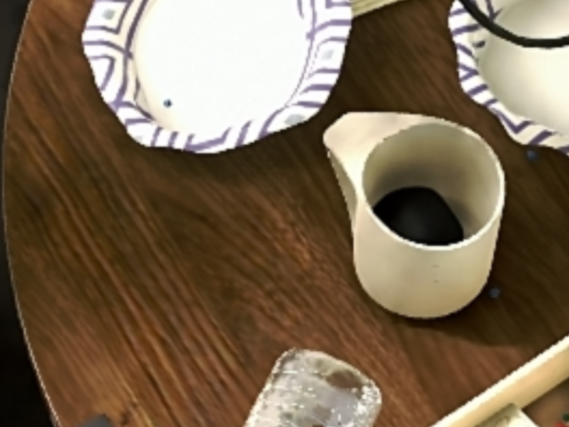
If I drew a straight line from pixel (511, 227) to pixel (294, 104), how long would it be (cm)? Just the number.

14

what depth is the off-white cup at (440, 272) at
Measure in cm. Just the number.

187

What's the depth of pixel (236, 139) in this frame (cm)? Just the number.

194

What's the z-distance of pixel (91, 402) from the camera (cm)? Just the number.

191

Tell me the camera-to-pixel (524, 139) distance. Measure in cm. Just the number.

194

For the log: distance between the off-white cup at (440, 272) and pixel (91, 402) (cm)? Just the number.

21

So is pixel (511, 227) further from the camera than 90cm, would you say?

yes

